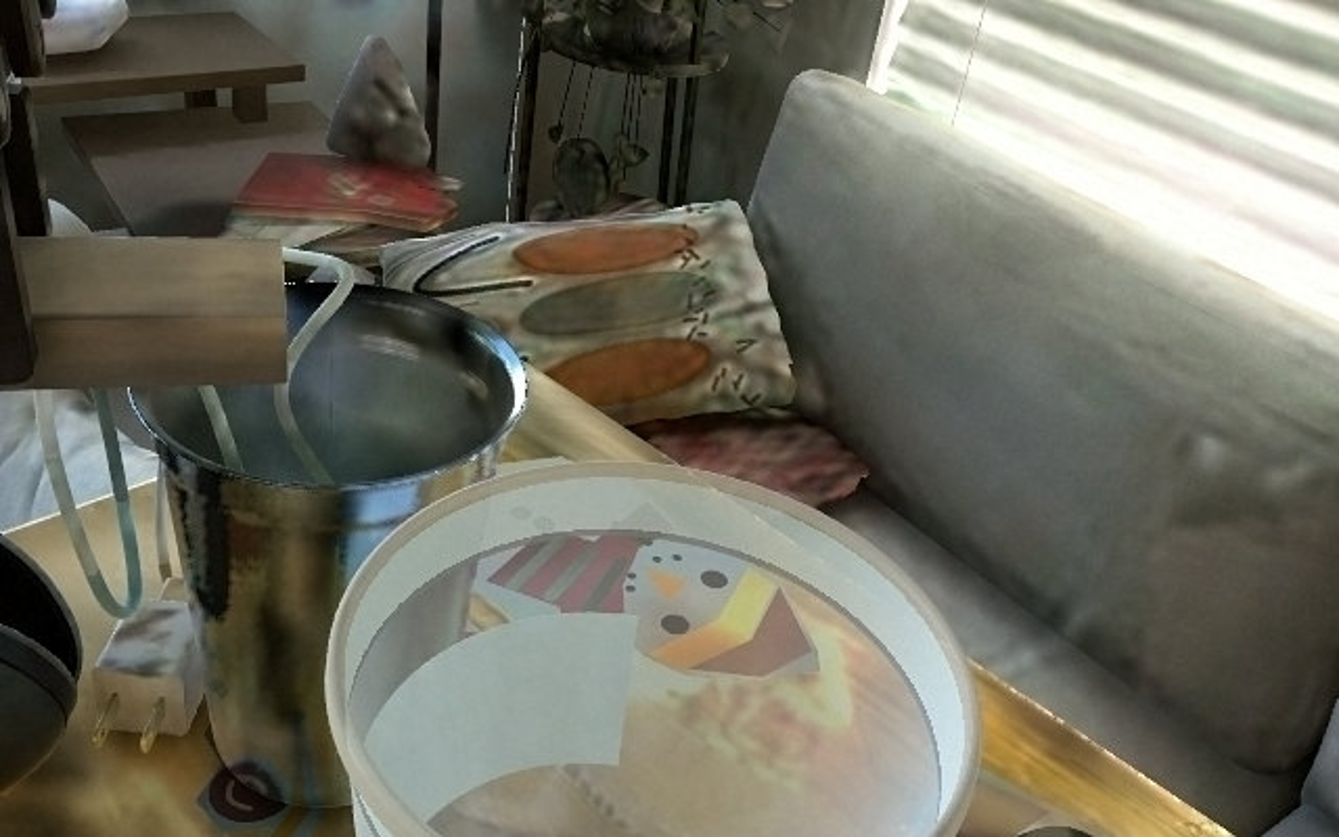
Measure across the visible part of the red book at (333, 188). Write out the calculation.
Real span ≈ 25.1 cm
Endpoints: (246, 180), (453, 200)
Span in pixels = √((453 - 246)² + (200 - 180)²) = 208 px
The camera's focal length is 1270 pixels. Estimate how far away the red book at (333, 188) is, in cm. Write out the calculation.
Distance from the camera = focal length × real span / span in pixels = 1270 × 25.1 / 208 = 153.3 cm
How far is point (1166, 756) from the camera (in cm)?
115.5
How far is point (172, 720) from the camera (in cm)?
36.1
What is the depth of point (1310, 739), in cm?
117.8
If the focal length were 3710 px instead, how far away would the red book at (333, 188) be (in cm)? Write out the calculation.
Distance from the camera = focal length × real span / span in pixels = 3710 × 25.1 / 208 = 447.7 cm
